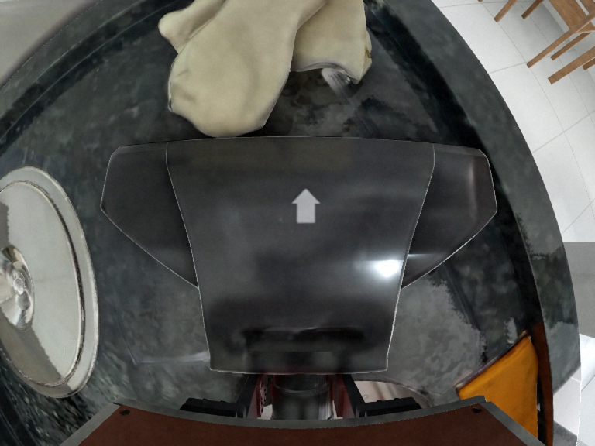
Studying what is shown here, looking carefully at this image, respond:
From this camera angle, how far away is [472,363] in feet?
0.579

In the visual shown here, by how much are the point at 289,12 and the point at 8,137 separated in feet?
1.054

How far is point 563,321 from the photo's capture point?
0.156m

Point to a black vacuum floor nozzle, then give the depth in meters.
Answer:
(291,235), 0.131 meters

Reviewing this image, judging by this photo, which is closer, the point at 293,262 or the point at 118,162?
the point at 293,262

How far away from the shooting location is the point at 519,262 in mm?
171

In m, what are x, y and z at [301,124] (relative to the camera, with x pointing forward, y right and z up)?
(0.186, 0.003, 0.067)

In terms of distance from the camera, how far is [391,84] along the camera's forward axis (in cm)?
18.8

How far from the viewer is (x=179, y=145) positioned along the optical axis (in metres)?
0.158

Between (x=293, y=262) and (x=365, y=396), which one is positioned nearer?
(x=293, y=262)

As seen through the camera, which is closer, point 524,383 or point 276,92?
point 276,92

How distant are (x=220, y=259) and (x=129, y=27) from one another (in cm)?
24.5

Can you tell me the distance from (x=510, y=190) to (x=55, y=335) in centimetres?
38.0

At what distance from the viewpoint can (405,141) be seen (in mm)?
160

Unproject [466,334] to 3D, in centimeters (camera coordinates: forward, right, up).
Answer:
(17.8, 12.8, -8.5)

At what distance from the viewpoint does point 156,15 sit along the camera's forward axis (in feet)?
0.632

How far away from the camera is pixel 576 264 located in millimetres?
344

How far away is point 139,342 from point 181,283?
0.062 m
